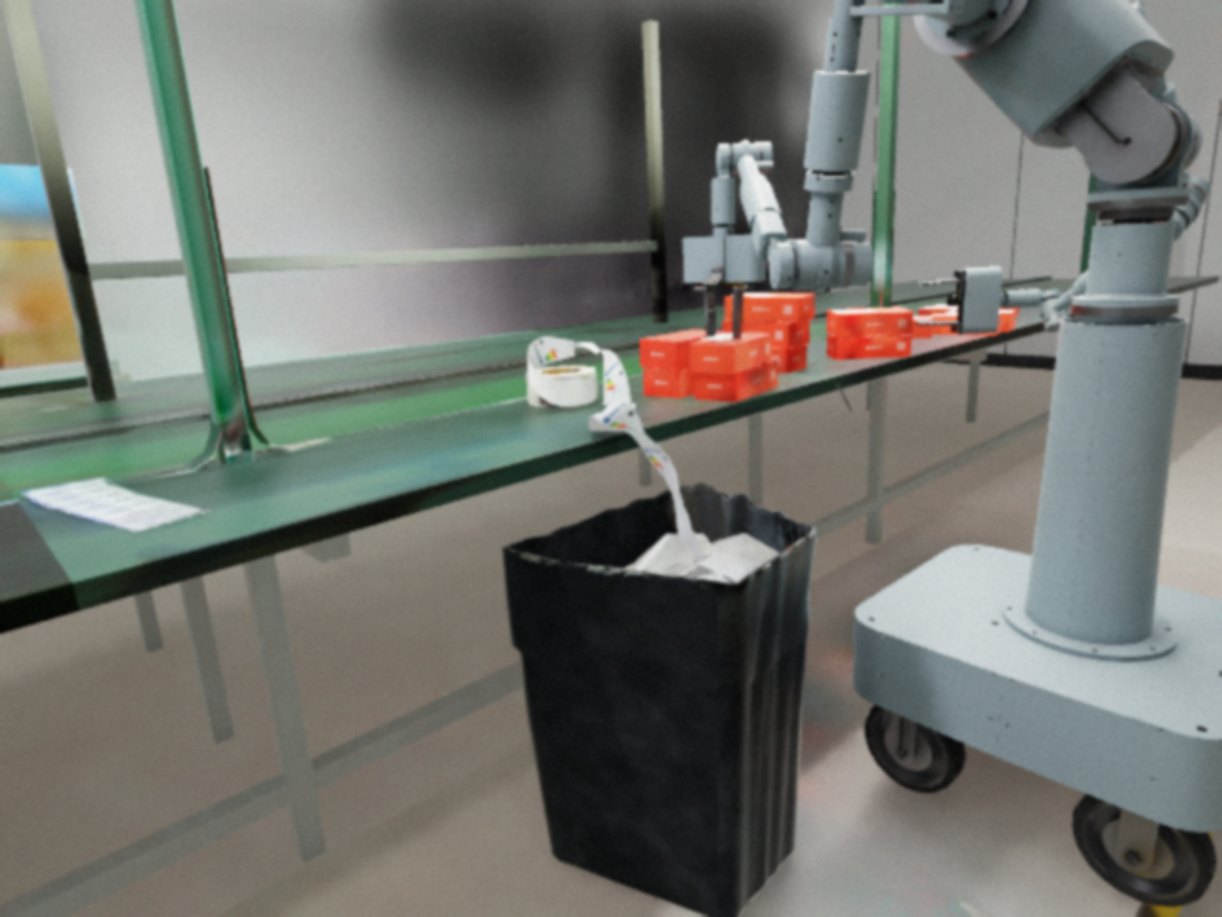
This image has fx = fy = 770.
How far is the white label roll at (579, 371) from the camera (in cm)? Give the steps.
Actual span ≈ 18.3 cm
Opposite edges: (529, 371), (624, 371)
Span in pixels = 624 − 529 = 95 px
Depth = focal length × actual span ÷ span in pixels = 770 × 18.3 ÷ 95 = 148.3 cm
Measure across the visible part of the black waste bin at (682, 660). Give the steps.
Actual span ≈ 65.4 cm
Opposite edges: (634, 890), (663, 491)
Span in pixels = √((663 − 634)² + (890 − 491)²) = 400 px
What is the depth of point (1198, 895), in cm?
108.9
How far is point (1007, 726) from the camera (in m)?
1.16
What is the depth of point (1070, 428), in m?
1.17
